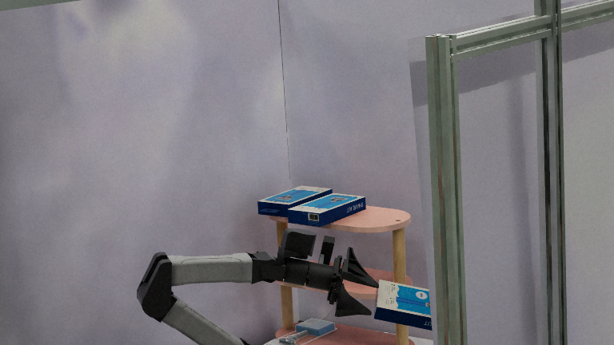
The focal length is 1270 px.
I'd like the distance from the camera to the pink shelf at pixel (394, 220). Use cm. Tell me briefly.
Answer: Looks like 307 centimetres.
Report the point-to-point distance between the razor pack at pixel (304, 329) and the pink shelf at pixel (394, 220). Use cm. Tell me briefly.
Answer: Best guess: 43 centimetres.
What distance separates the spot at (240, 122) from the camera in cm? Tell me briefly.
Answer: Roughly 325 centimetres from the viewpoint.
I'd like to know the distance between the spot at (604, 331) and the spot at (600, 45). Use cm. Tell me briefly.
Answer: Somewhere around 49 centimetres.
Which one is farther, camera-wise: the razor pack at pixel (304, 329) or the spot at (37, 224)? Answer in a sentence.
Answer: My answer is the razor pack at pixel (304, 329).
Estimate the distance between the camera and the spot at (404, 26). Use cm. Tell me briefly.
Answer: Estimated at 313 centimetres.
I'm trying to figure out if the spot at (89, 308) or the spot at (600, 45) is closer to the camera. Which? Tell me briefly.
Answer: Going with the spot at (600, 45).
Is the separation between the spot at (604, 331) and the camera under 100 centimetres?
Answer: no
